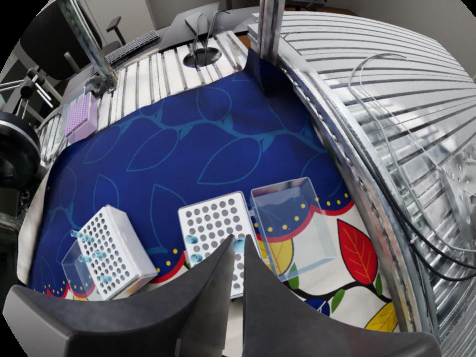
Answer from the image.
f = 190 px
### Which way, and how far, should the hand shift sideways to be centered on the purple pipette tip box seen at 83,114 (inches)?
Left 14.4 in.

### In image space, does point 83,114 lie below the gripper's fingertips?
No.

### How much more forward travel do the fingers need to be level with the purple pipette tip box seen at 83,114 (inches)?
9.9 in.

